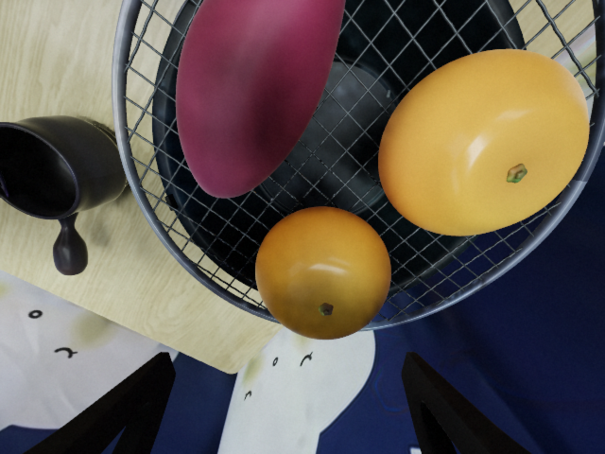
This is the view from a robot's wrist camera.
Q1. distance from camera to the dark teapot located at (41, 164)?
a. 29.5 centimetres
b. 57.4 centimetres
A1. a

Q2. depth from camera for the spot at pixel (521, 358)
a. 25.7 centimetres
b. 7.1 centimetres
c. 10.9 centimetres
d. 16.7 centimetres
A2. d

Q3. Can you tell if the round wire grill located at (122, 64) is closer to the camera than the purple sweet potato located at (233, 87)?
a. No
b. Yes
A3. a

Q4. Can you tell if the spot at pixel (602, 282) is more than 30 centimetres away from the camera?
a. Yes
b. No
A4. b

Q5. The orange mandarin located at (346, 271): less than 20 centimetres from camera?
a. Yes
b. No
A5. a

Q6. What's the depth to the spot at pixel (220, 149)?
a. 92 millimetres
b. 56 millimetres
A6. a

